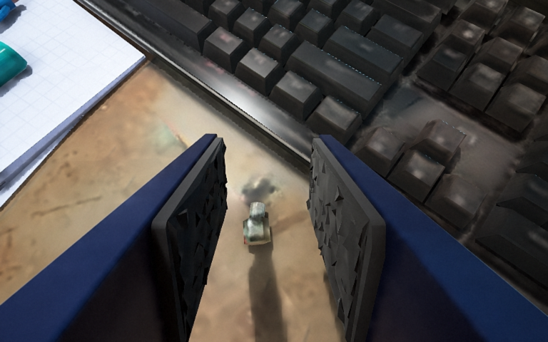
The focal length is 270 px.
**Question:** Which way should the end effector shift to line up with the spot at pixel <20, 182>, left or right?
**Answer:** left

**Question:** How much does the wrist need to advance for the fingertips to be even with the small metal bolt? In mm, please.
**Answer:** approx. 20mm

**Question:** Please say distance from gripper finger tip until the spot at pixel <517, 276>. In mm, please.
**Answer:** approx. 116mm

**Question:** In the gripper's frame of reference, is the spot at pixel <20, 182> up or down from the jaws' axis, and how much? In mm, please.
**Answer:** down by 21mm

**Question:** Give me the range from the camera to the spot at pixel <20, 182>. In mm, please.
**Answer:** approx. 135mm

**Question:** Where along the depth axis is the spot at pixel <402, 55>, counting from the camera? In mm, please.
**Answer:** approx. 141mm

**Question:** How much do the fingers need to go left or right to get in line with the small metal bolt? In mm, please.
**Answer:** left by 5mm

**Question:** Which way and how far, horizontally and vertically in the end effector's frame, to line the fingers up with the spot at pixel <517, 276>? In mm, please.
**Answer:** right by 105mm; down by 49mm

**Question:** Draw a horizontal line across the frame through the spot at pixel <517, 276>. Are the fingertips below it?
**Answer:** no

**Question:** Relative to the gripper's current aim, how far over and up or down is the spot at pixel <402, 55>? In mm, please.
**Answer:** right by 71mm; up by 40mm

